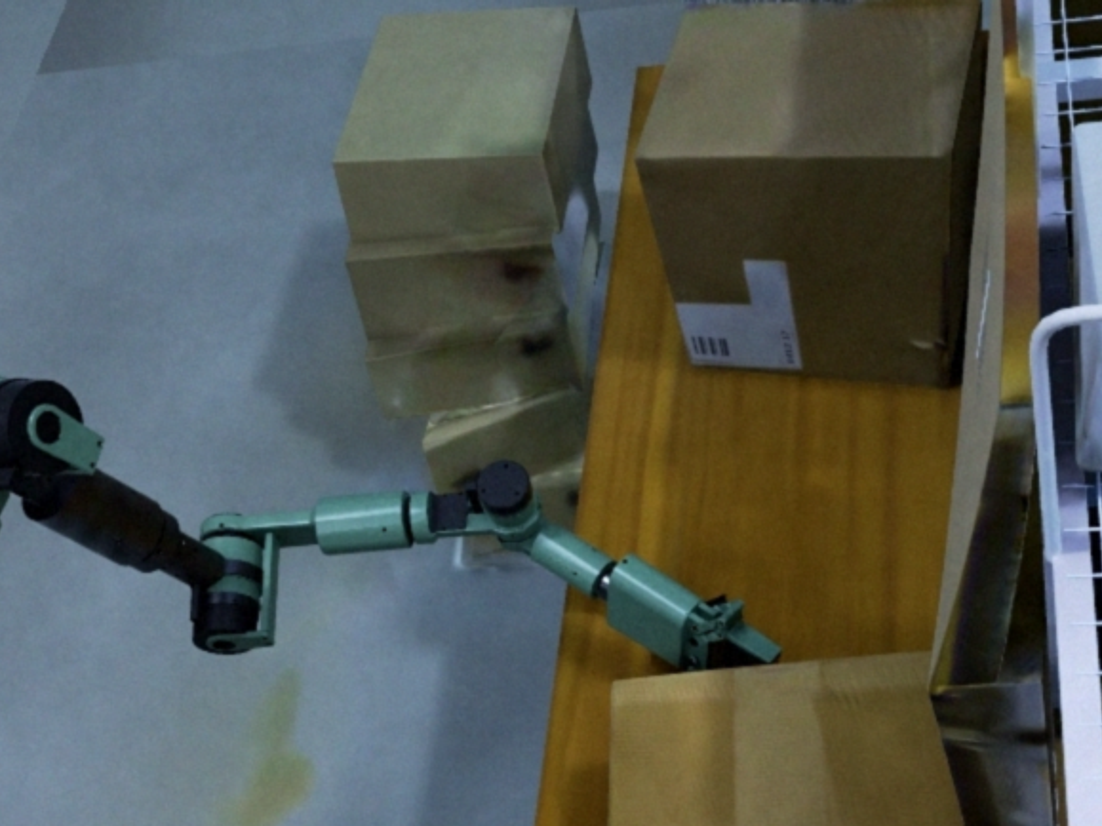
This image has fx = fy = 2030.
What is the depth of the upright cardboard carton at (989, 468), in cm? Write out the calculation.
Actual span ~ 45.4 cm
Opposite edges: (970, 684), (1026, 78)
Span in pixels = sqrt((1026 - 970)**2 + (684 - 78)**2) = 609 px
Depth = focal length * actual span / span in pixels = 2030 * 45.4 / 609 = 151.3 cm
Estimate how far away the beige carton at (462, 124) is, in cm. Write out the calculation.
Actual span ~ 40.3 cm
Opposite edges: (342, 130), (583, 119)
Span in pixels = sqrt((583 - 342)**2 + (130 - 119)**2) = 241 px
Depth = focal length * actual span / span in pixels = 2030 * 40.3 / 241 = 339.5 cm
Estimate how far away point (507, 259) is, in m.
3.143
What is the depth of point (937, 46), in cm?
220.4
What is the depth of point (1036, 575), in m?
1.633
